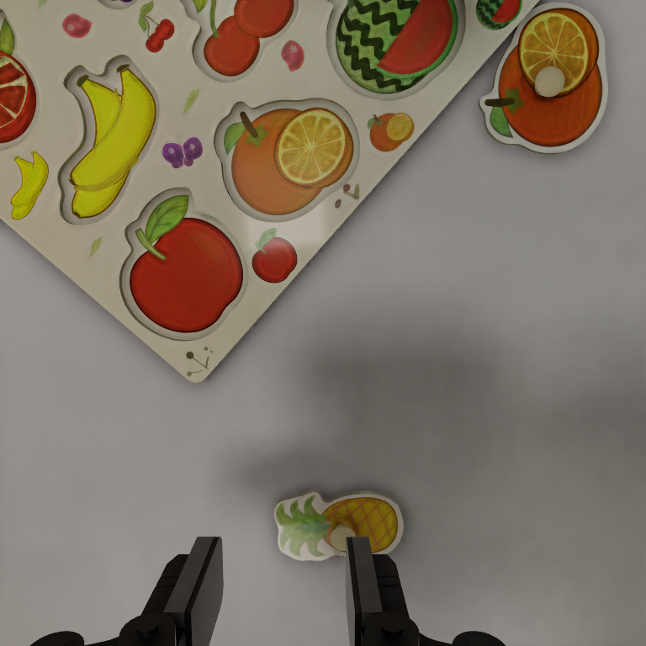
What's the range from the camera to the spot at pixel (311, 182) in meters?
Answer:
It's roughly 0.271 m from the lens.
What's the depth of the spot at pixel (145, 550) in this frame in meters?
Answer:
The camera is 0.304 m from the spot at pixel (145, 550).
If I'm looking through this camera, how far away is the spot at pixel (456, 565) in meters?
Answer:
0.299 m.
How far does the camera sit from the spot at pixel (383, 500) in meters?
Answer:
The spot at pixel (383, 500) sits about 0.291 m away.
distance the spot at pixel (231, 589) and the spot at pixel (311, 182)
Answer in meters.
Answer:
I get 0.220 m.
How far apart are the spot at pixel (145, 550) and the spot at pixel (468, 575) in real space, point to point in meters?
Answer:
About 0.175 m.
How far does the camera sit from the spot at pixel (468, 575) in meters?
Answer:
0.299 m from the camera.
